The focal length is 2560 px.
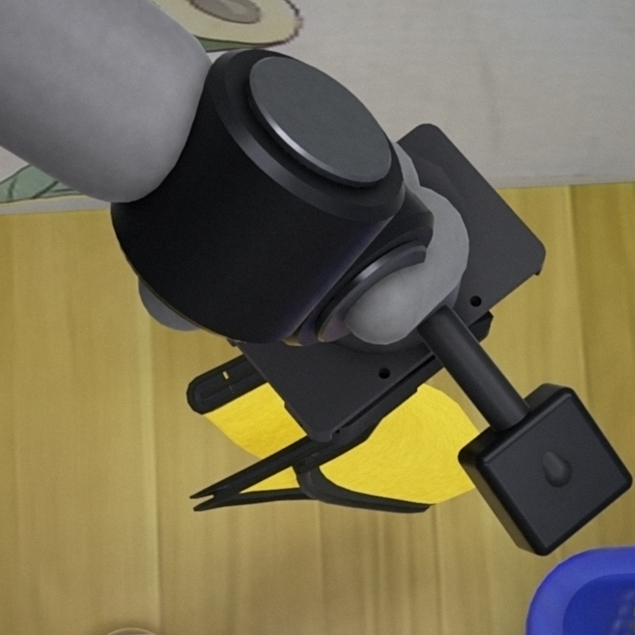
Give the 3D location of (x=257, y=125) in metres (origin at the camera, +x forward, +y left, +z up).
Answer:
(0.672, 0.016, 0.050)

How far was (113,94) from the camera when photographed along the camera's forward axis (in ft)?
2.19

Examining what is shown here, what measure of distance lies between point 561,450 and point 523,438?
0.01m

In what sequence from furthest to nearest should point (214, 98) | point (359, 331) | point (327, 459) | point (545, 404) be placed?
point (327, 459) → point (545, 404) → point (359, 331) → point (214, 98)

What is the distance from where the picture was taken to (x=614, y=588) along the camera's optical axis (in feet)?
3.74

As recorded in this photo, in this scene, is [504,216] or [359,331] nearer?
[359,331]

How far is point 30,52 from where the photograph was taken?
2.173 feet

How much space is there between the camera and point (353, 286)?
2.416 ft

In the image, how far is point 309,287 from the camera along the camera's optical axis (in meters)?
0.69

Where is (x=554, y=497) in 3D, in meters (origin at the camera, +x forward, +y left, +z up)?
(0.830, -0.077, -0.058)

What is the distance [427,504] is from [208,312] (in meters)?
0.42

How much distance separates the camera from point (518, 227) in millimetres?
867

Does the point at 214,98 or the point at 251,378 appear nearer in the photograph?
the point at 214,98

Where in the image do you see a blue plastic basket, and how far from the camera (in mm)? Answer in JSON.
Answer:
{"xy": [597, 609], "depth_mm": 1149}

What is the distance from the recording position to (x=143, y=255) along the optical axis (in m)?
0.69

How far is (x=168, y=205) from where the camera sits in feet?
2.24

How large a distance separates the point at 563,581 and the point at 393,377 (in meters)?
0.31

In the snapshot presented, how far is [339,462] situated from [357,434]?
0.11m
